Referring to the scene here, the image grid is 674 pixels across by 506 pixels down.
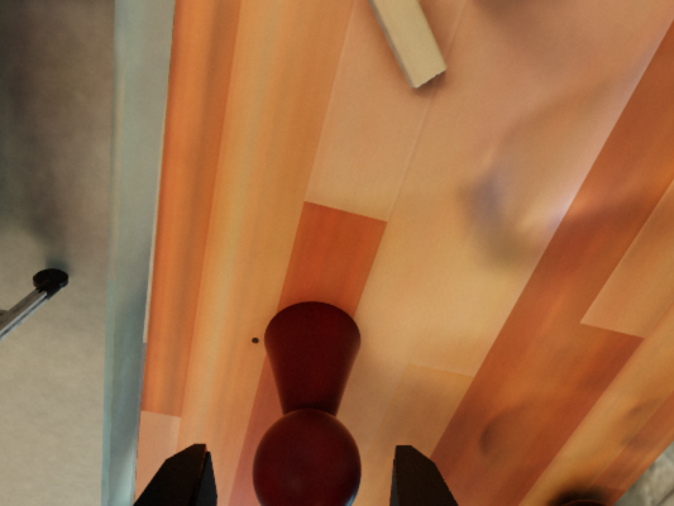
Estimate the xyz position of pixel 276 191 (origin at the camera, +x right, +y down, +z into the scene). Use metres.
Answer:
(-0.021, -0.021, 0.136)

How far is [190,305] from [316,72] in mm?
97

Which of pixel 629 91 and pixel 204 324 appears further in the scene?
pixel 204 324

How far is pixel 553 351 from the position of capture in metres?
0.170

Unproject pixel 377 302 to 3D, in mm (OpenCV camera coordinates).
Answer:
(16, 20, 157)

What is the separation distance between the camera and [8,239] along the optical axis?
2.351 feet

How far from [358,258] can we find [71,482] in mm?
1255

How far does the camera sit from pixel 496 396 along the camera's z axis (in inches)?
7.11

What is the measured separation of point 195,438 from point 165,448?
17 mm

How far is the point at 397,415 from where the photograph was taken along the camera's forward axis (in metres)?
0.184

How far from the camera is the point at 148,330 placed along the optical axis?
16.0 centimetres

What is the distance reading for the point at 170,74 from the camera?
119 mm

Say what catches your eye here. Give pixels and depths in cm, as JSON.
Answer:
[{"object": "dark red toy", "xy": [286, 464], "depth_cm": 10.1}, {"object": "wooden stick", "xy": [404, 24], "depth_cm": 10.7}]

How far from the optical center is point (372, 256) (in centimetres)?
14.8

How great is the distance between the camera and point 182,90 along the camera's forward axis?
12.1cm

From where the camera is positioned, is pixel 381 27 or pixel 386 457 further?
pixel 386 457

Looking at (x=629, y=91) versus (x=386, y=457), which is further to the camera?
(x=386, y=457)

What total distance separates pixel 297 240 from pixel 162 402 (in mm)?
101
